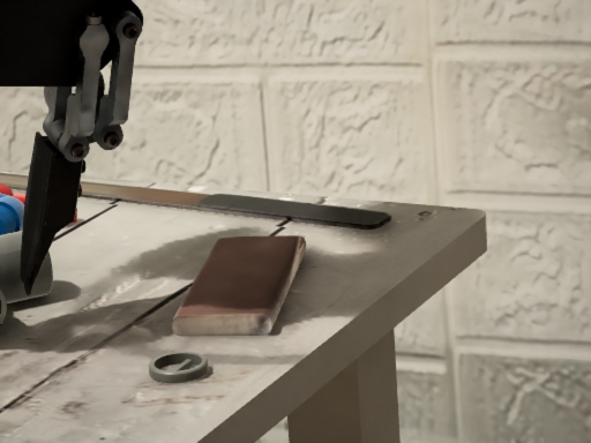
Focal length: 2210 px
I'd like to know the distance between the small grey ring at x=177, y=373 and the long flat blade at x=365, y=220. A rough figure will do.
18 centimeters
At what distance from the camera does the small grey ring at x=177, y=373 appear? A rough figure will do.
77 centimeters
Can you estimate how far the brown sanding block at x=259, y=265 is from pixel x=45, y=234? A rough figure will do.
9 centimeters
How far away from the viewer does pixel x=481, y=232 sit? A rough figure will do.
93 centimeters
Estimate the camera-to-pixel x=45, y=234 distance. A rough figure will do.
81 centimeters
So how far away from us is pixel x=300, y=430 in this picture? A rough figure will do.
94 centimeters
